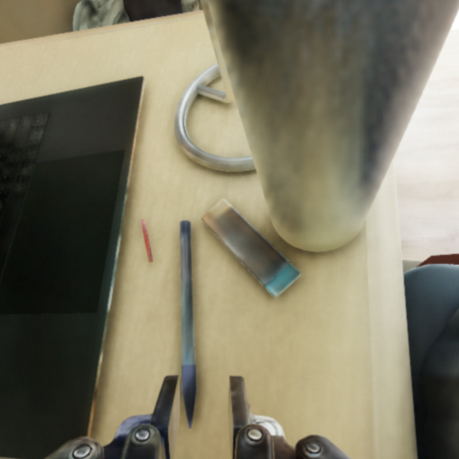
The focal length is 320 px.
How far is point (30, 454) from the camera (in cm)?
21.6
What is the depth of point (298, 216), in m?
0.19
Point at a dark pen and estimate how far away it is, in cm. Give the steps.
Location: (186, 265)
Edge pixels: (187, 220), (189, 428)
Size in the image = sqrt((189 - 187)**2 + (428 - 220)**2) = 208 px
Physical size ~ 14.6 cm
Depth = focal length * physical size / size in the image = 320 * 14.6 / 208 = 22.5 cm
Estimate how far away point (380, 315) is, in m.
0.21
